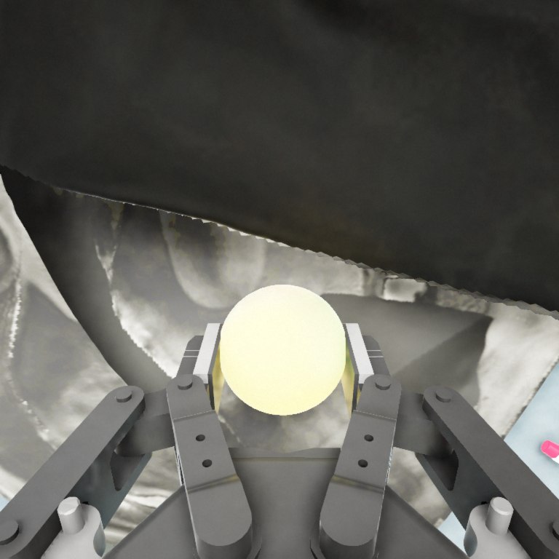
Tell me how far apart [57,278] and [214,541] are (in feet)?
0.720

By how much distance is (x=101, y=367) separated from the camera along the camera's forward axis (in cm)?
22.9

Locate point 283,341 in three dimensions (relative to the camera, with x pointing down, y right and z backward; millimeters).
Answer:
(21, 1, -158)

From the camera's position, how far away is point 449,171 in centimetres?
16.5

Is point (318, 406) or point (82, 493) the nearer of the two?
point (82, 493)

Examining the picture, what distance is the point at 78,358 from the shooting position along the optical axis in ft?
0.750

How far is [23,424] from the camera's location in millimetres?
219

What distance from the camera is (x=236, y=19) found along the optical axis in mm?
146

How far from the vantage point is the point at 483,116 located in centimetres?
15.3

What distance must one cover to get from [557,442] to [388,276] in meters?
0.128

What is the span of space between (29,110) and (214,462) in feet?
0.477

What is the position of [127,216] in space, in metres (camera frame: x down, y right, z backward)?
(-0.038, -0.093, -0.278)

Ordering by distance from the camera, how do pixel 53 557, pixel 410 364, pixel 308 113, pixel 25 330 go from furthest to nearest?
pixel 410 364 → pixel 25 330 → pixel 308 113 → pixel 53 557

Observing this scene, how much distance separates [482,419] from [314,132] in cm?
10.9

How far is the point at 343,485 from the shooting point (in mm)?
103

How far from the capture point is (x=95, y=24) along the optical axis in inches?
5.97
